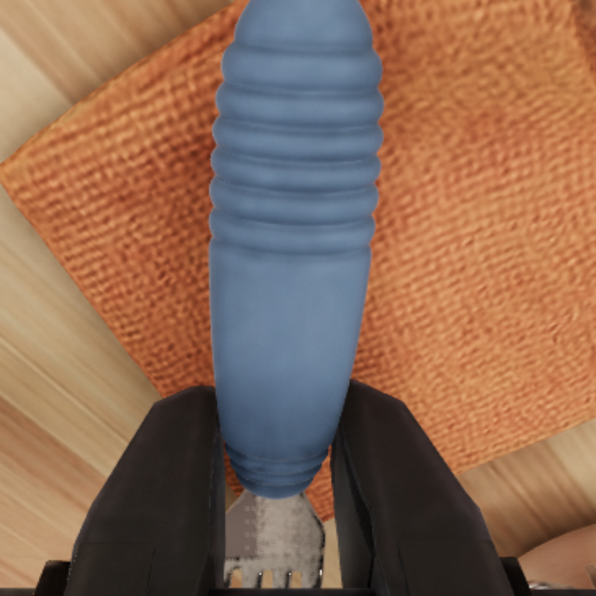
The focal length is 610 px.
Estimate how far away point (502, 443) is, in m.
0.134
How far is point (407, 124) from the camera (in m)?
0.096
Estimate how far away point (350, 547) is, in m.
0.092
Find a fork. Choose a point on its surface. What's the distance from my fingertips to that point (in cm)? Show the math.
Where the fingertips would meet: at (278, 427), depth ≈ 11.6 cm
Fork: at (286, 232), depth ≈ 7.9 cm
Ahead = object depth - fingertip depth = 7.9 - 11.6 = -3.7 cm
Right of the fingertips ≈ 0.0 cm
Down from the fingertips ≈ -3.0 cm
Distance = √(ahead² + right² + down²) = √((-3.7)² + 0.0² + (-3.0)²) = 4.8 cm
